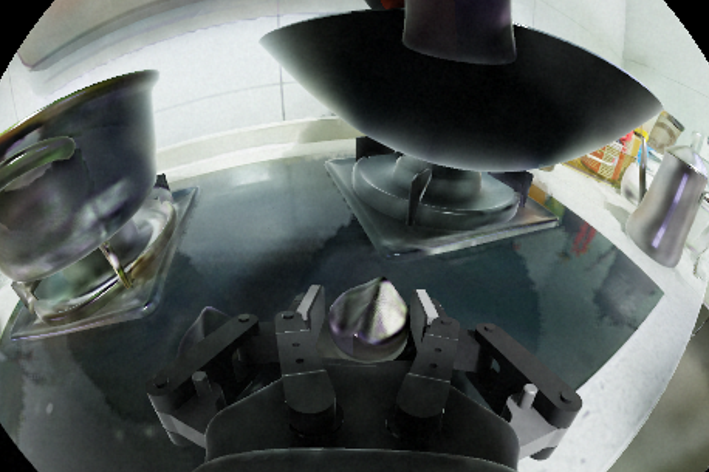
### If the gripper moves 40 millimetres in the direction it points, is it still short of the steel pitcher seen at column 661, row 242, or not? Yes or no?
Yes

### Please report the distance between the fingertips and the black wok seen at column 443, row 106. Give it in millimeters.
About 121 millimetres

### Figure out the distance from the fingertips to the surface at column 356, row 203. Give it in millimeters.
About 147 millimetres

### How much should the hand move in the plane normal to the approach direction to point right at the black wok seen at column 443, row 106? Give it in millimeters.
Right: 42 millimetres, up: 113 millimetres

